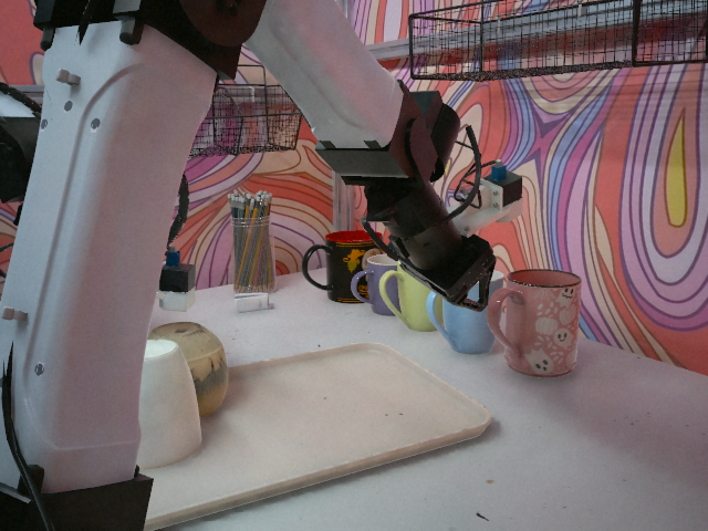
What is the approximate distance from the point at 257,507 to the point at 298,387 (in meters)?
0.228

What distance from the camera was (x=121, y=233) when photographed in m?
0.265

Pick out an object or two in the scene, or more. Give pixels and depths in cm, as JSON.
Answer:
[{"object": "clear pencil cup", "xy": [257, 251], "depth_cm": 112.4}, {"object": "pink mug", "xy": [527, 295], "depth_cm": 73.0}, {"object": "cream tray", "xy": [360, 387], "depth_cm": 72.9}, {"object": "wire basket", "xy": [288, 148], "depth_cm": 118.3}]

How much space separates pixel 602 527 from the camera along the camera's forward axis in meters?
0.478

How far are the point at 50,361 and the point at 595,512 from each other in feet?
1.418

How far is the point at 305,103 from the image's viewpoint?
431 mm

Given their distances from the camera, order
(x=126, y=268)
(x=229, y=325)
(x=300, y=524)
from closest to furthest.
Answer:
(x=126, y=268) → (x=300, y=524) → (x=229, y=325)

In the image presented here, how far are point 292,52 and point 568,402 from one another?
502mm

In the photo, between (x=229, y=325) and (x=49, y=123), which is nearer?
(x=49, y=123)

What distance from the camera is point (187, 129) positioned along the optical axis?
28.8 cm

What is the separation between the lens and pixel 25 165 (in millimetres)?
607

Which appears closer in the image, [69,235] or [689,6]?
[69,235]

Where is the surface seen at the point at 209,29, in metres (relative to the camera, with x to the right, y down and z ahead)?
(-0.064, -0.104, 0.272)

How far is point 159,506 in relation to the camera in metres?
0.511

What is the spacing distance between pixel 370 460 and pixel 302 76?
33.7 cm

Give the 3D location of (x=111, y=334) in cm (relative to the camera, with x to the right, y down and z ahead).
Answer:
(-10.4, 3.0, 26.5)

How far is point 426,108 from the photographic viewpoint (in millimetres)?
564

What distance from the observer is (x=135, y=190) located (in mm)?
269
